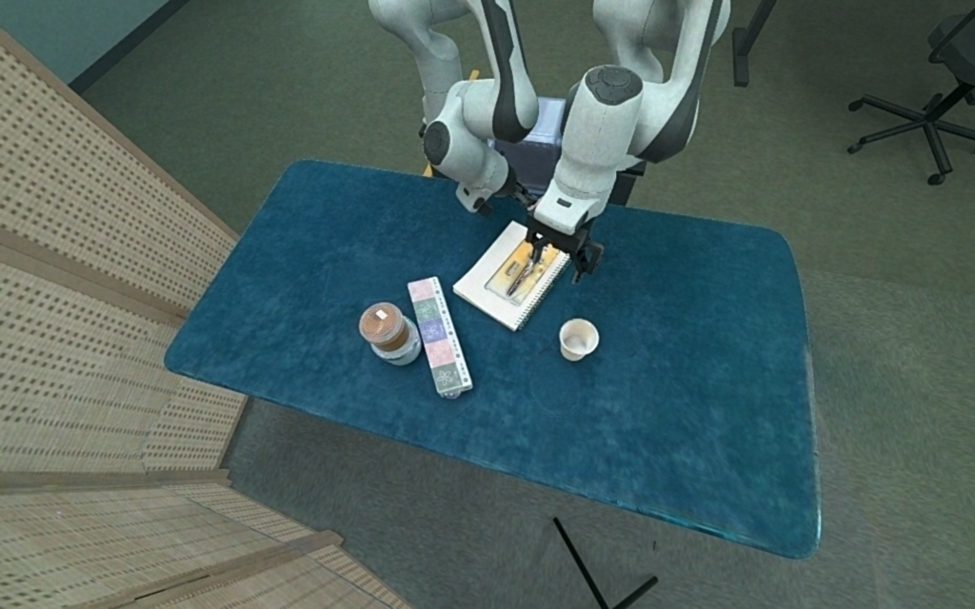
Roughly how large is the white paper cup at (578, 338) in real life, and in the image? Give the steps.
Actual span ≈ 8.3 cm
Opposite edges: (578, 319), (578, 359)
Apparent span = 359 - 319 = 40 px
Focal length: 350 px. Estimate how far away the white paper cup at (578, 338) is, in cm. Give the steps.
Depth = focal length · actual span / apparent span = 350 · 8.3 / 40 = 72.6 cm
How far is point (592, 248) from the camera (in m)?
0.598
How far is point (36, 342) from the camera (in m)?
0.825
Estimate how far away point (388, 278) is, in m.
0.876
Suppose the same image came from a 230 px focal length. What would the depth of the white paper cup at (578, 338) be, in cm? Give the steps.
Depth = focal length · actual span / apparent span = 230 · 8.3 / 40 = 47.7 cm
